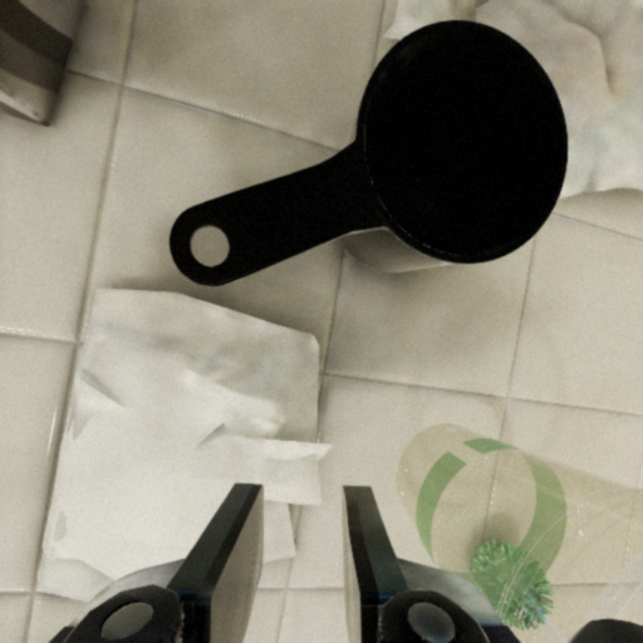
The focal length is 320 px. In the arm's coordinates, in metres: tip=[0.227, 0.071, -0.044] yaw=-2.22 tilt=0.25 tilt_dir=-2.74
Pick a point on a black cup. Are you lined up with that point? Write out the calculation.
Black cup: at (450, 109)
Where the gripper would land: (285, 449)
Gap right in the image ≈ 0.072 m
Gap up in the image ≈ 0.140 m
Image right, in the arm's axes = (cos(yaw), sin(yaw)) = (cos(-2.22), sin(-2.22)) = (-0.605, -0.797)
Image up, in the arm's axes = (-sin(yaw), cos(yaw)) = (0.797, -0.605)
Move = gap right * image right + gap up * image up = 0.072 * (-0.605, -0.797) + 0.140 * (0.797, -0.605) = (0.068, -0.142) m
Target = tip + move = (0.227, 0.071) + (0.068, -0.142) = (0.295, -0.071) m
Distance to move = sqrt(0.068^2 + (-0.142)^2) = 0.157 m
Lined up (within 0.02 m)? 0.157 >= 0.02, so no
